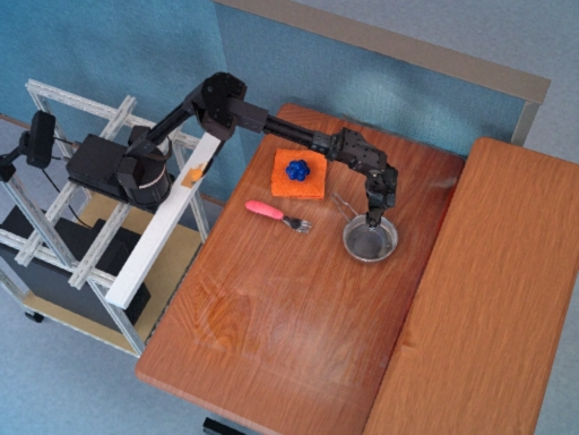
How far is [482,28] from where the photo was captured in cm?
243.0

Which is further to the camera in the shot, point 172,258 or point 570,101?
point 570,101

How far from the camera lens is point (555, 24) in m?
2.421

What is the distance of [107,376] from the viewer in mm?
1906

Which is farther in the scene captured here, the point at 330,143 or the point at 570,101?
the point at 570,101

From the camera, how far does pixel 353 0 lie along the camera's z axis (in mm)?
2527

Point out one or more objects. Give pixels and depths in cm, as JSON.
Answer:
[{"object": "blue grapes", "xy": [293, 170], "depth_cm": 139.8}, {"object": "fork", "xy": [260, 209], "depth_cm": 138.1}, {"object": "silver pan", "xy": [374, 245], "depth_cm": 134.4}, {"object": "orange towel", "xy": [309, 189], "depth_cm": 140.7}]

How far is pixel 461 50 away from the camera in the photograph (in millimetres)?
2388

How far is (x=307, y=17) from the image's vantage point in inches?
52.74

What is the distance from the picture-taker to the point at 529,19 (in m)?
2.438

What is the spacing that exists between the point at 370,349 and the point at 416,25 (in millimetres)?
1516

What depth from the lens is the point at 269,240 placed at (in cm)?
136.4

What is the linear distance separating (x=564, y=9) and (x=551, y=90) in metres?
0.357

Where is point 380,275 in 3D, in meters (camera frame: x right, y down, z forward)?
(0.165, 0.106, 1.316)

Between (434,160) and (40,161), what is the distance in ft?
2.489

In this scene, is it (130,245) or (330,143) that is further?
(130,245)

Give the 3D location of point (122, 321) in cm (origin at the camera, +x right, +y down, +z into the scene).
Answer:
(-36.0, 22.3, 156.7)

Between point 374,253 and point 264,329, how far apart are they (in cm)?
24.7
